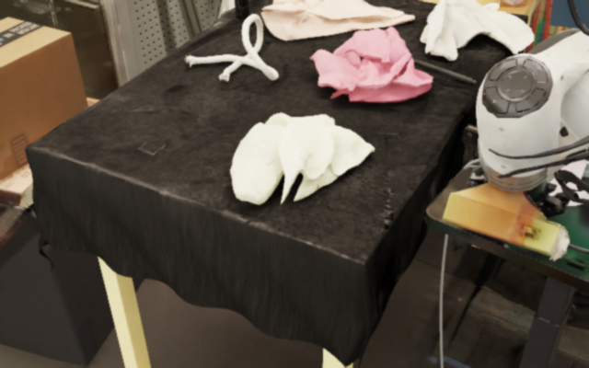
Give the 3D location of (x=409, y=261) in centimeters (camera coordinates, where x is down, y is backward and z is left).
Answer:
(12.4, -111.0, -18.4)

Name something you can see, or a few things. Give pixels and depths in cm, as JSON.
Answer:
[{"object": "pen", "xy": [444, 72], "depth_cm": 131.8}, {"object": "white cloth", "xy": [457, 22], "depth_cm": 141.3}, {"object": "white rope", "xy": [252, 56], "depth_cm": 125.6}, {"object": "pink cloth", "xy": [393, 64], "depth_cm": 125.8}, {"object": "pale green cloth", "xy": [278, 139], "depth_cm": 107.0}]

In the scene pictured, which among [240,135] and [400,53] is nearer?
[240,135]

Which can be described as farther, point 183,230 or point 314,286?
point 183,230

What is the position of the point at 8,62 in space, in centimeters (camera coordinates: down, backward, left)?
(-27.1, -155.4, 63.6)

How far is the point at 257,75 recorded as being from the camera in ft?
4.385

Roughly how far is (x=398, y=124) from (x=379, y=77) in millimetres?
94

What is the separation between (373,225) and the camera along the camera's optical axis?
0.974 m

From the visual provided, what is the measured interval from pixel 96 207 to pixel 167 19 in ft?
4.226

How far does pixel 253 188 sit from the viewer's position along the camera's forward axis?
0.990 metres

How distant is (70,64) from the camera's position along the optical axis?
5.561 feet

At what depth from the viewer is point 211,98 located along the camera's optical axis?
4.165 ft

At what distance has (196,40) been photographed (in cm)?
145.3

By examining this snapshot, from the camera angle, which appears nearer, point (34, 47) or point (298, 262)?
point (298, 262)

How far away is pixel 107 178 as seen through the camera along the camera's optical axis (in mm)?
1085

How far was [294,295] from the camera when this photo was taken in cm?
100.1

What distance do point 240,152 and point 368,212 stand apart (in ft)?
0.721

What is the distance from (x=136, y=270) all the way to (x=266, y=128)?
0.328 meters
